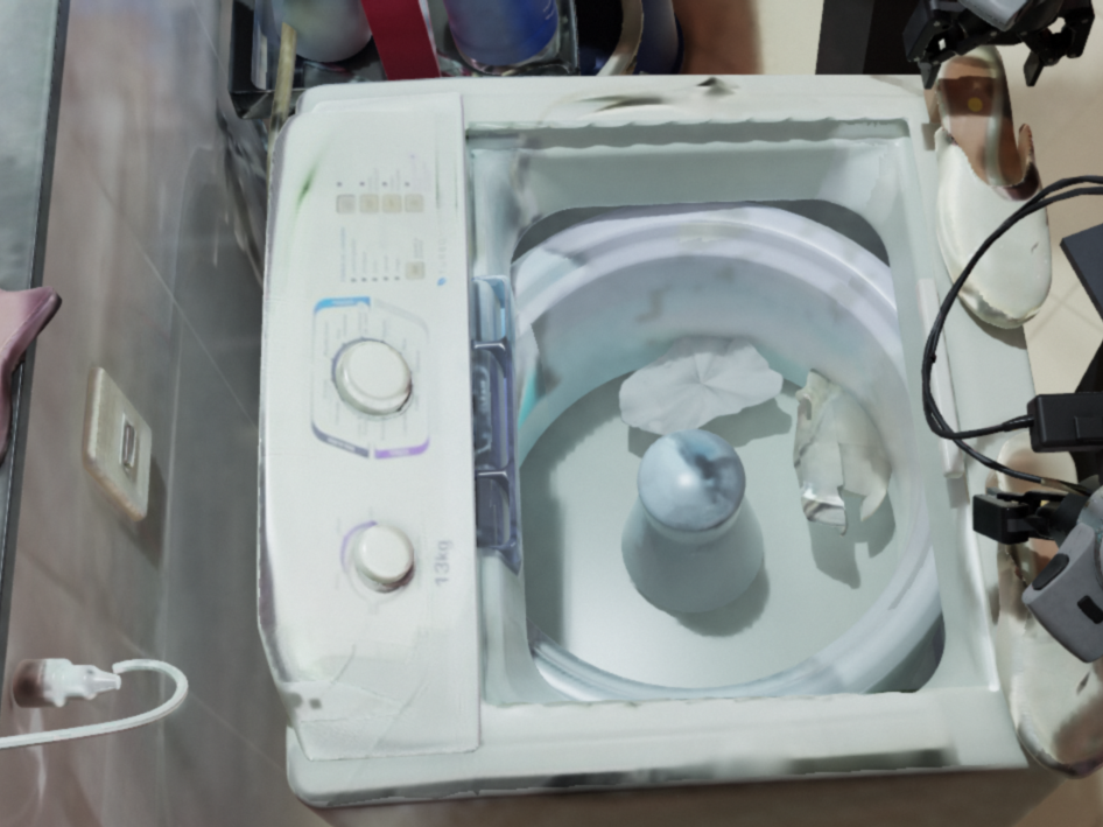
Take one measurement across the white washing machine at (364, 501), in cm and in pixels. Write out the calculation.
True span ≈ 54.8 cm
Edges: (354, 99), (371, 757)
Span in the image = √((371 - 354)² + (757 - 99)²) = 658 px
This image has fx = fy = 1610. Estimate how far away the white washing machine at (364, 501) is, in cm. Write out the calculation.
Depth = focal length × true span / span in the image = 1610 × 54.8 / 658 = 134.1 cm
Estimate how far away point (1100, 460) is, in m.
1.084
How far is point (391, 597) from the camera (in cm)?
120.2
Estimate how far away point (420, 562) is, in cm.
122.5
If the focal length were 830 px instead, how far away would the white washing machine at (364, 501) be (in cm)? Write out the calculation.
Depth = focal length × true span / span in the image = 830 × 54.8 / 658 = 69.1 cm
